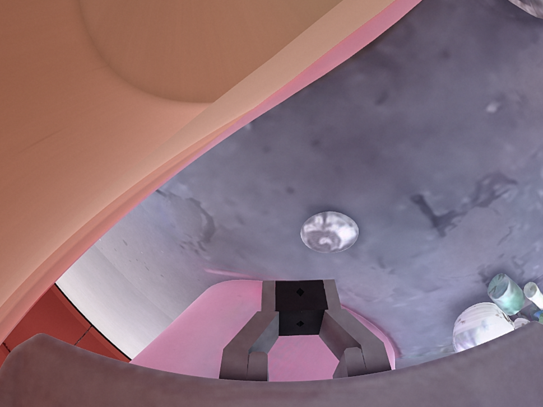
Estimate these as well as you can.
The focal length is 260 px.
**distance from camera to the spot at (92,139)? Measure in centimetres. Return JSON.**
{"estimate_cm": 9.6}

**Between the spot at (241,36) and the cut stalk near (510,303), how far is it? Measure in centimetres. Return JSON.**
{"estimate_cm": 21.6}

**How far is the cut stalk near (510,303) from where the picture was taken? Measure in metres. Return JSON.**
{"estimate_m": 0.101}

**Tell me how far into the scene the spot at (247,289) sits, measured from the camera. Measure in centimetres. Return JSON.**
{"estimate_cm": 19.3}

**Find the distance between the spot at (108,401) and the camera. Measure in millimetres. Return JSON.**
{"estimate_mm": 42}

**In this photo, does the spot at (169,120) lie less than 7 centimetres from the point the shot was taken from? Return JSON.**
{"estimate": false}

